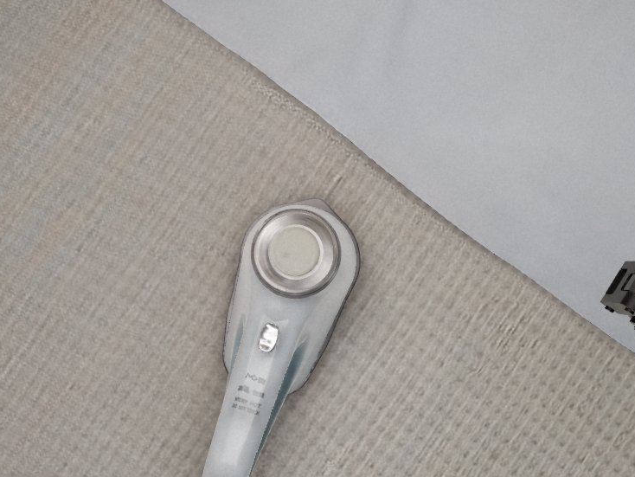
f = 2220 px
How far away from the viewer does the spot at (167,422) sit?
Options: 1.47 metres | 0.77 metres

1.47 metres

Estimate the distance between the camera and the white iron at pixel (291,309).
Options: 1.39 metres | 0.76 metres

1.39 metres

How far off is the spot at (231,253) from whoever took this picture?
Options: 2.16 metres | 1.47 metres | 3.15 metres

1.47 metres

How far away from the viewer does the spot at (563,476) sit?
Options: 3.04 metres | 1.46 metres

1.46 metres

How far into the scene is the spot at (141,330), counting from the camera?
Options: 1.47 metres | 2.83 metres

1.47 metres

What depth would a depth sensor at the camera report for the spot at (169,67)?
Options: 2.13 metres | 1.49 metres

1.49 metres

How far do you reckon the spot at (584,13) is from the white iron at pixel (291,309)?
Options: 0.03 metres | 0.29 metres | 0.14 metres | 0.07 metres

0.29 metres

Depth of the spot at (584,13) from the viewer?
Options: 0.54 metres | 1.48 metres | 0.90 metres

1.48 metres

